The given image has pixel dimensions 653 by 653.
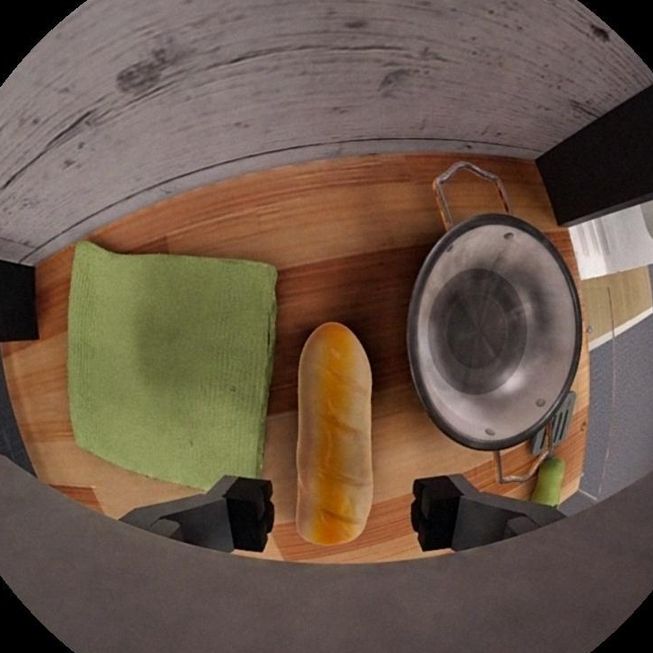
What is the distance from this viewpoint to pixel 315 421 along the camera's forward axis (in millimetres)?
94

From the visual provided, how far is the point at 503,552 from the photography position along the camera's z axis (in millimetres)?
25

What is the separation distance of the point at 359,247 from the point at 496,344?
8.4 cm

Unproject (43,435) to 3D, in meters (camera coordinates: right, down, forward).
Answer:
(-0.183, 0.069, 0.107)

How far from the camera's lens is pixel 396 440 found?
0.404 feet

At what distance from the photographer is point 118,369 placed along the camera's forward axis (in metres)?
0.106

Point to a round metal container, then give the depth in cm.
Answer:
(462, 317), 12.4 cm

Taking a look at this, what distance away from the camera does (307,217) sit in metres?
0.119

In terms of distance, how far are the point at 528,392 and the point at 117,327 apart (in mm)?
199

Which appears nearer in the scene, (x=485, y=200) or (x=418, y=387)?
(x=418, y=387)

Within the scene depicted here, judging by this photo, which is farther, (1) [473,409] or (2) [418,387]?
(1) [473,409]

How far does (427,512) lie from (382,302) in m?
0.086

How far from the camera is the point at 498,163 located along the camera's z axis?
127mm

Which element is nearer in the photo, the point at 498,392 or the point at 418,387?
the point at 418,387

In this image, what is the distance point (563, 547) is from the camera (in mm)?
20

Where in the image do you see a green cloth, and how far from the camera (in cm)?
[160,372], 10.8 cm

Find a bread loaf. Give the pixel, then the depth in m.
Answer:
(343, 454), 0.093 m

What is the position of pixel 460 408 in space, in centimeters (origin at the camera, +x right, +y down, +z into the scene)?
(6.0, 3.7, 11.4)

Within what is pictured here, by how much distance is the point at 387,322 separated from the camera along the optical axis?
0.122 metres

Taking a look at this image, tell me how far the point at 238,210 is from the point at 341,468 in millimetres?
114
